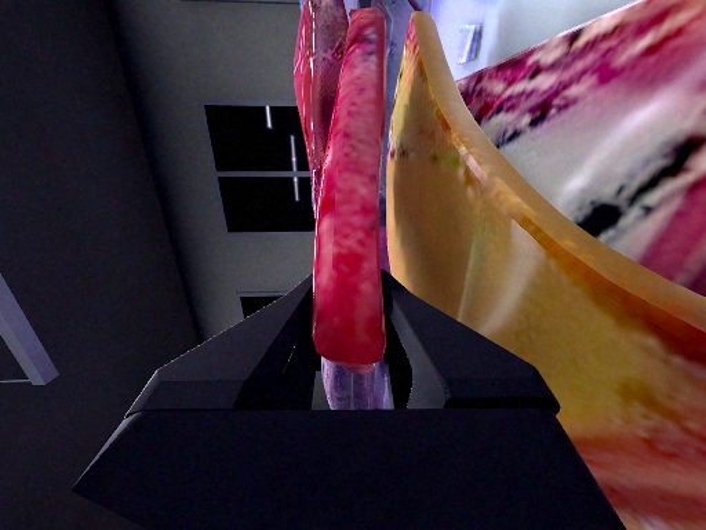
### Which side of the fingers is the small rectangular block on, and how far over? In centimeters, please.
11.4 right

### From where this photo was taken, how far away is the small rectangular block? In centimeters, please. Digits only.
24.0

